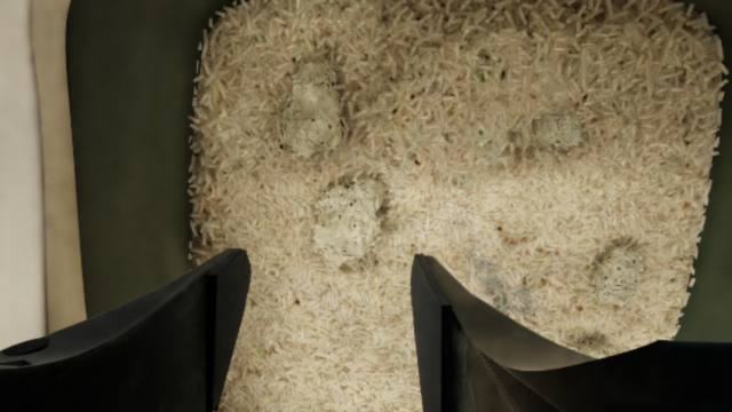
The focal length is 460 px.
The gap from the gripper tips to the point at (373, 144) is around 70 mm.
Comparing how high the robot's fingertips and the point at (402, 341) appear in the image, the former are higher.
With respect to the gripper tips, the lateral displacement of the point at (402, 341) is 28 mm to the right.
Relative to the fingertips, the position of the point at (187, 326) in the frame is lower.
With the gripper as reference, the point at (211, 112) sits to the left.
